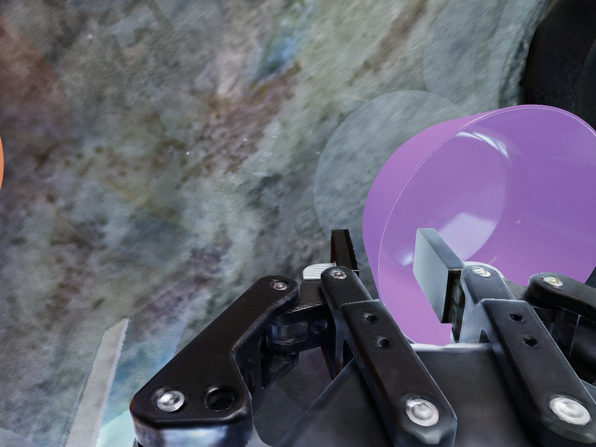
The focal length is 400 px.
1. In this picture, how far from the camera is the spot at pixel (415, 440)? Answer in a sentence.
I'd say 0.065 metres.
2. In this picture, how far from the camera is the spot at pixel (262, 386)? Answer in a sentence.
I'd say 0.111 metres.
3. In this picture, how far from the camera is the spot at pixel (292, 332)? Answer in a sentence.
I'd say 0.121 metres.
